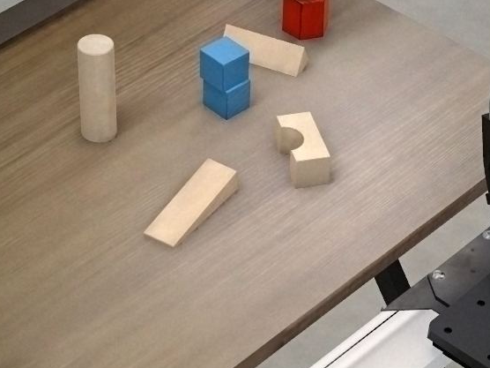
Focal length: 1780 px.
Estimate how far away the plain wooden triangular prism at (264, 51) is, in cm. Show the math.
Physical size ≈ 2.7 cm
Edges: (260, 66), (269, 37)
Size in the image = √((269 − 260)² + (66 − 37)²) = 30 px
Depth = focal length × physical size / size in the image = 1780 × 2.7 / 30 = 160.2 cm
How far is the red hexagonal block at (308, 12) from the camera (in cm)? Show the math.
Physical size ≈ 4.2 cm
Edges: (283, 12), (328, 12)
Size in the image = 328 − 283 = 45 px
Depth = focal length × physical size / size in the image = 1780 × 4.2 / 45 = 166.1 cm
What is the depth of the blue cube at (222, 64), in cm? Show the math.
Physical size ≈ 4.9 cm
Edges: (200, 76), (249, 51)
Size in the image = √((249 − 200)² + (76 − 51)²) = 55 px
Depth = focal length × physical size / size in the image = 1780 × 4.9 / 55 = 158.6 cm
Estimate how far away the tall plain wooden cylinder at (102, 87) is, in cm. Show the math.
Physical size ≈ 2.9 cm
Edges: (79, 89), (115, 87)
Size in the image = √((115 − 79)² + (89 − 87)²) = 36 px
Depth = focal length × physical size / size in the image = 1780 × 2.9 / 36 = 143.4 cm
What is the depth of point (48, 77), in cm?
154.2
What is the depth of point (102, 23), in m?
1.607
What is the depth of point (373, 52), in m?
1.588
